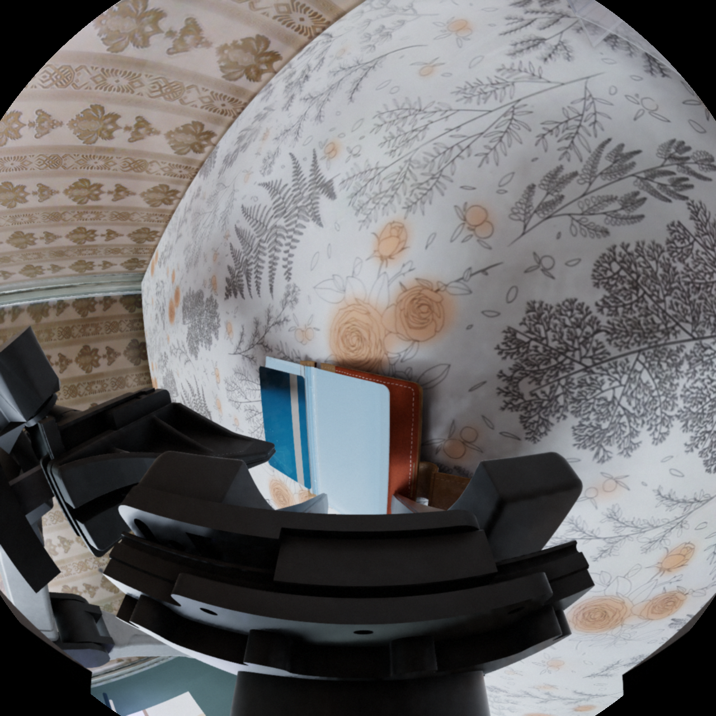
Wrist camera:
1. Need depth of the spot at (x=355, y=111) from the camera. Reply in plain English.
I'd estimate 5.4 inches.
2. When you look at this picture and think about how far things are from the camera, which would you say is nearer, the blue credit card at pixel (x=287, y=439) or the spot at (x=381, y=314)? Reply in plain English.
The spot at (x=381, y=314) is closer to the camera.
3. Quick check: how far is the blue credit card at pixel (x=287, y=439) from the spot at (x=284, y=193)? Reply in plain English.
Estimated: 7.1 inches.
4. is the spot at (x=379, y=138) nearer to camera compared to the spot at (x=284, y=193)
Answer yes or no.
yes
